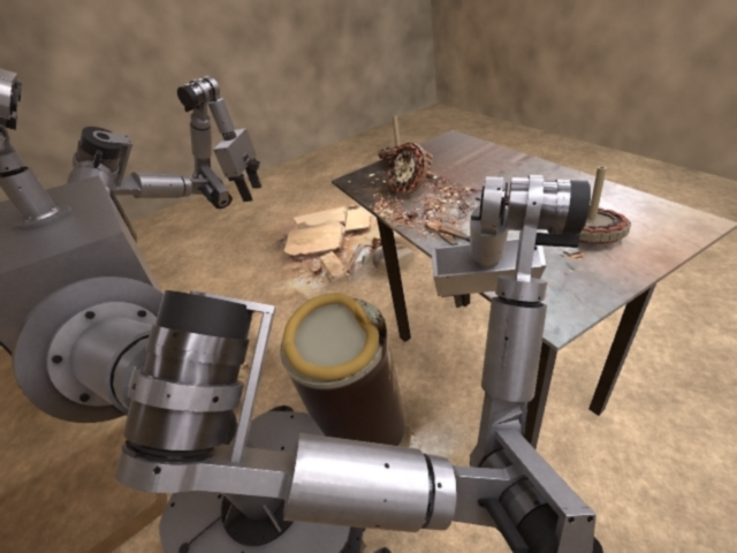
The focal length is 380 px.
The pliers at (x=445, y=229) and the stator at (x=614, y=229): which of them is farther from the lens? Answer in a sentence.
From the camera's viewpoint, the farther of the pliers at (x=445, y=229) and the stator at (x=614, y=229) is the pliers.
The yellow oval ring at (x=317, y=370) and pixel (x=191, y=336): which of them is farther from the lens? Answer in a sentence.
From the camera's viewpoint, the farther of the yellow oval ring at (x=317, y=370) and pixel (x=191, y=336) is the yellow oval ring at (x=317, y=370).
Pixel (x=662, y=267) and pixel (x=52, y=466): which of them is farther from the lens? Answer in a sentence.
From the camera's viewpoint, the farther of pixel (x=662, y=267) and pixel (x=52, y=466) is pixel (x=52, y=466).
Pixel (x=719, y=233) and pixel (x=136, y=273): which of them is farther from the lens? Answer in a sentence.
From the camera's viewpoint, the farther of pixel (x=719, y=233) and pixel (x=136, y=273) is pixel (x=719, y=233).
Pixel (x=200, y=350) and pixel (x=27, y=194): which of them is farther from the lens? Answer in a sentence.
From the camera's viewpoint, the farther of pixel (x=200, y=350) and pixel (x=27, y=194) is pixel (x=27, y=194).
